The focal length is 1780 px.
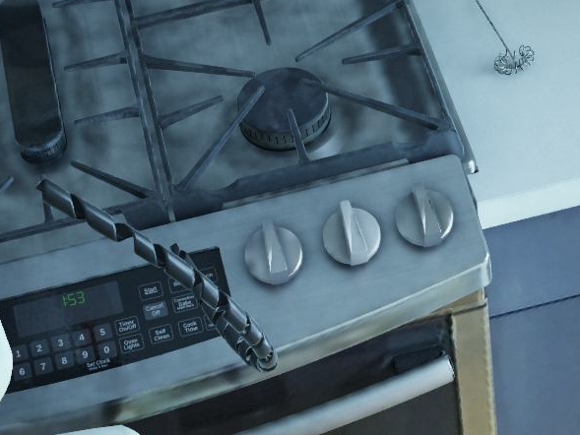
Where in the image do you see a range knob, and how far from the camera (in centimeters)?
(361,238), 157.1 centimeters

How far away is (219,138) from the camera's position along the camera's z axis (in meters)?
1.675

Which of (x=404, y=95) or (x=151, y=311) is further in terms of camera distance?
(x=404, y=95)

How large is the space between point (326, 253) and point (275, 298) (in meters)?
0.062

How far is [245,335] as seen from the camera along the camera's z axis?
113.6 centimetres

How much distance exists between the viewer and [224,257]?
1.609 m

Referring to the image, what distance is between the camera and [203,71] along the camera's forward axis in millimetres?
1743

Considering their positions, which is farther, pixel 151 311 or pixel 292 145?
pixel 292 145

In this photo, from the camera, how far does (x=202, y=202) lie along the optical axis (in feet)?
5.354

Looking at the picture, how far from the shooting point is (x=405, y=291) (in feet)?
5.215

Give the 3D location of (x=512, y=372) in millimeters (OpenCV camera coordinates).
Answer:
(236, 164, 1888)

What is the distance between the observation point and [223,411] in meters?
1.722

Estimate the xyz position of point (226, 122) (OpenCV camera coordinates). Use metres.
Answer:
(-0.063, -0.095, 1.781)

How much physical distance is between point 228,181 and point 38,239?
0.627 feet

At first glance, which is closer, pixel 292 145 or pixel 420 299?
pixel 420 299

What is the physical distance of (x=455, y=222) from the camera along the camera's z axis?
161.1cm

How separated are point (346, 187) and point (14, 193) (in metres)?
0.351

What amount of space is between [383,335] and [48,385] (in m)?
0.323
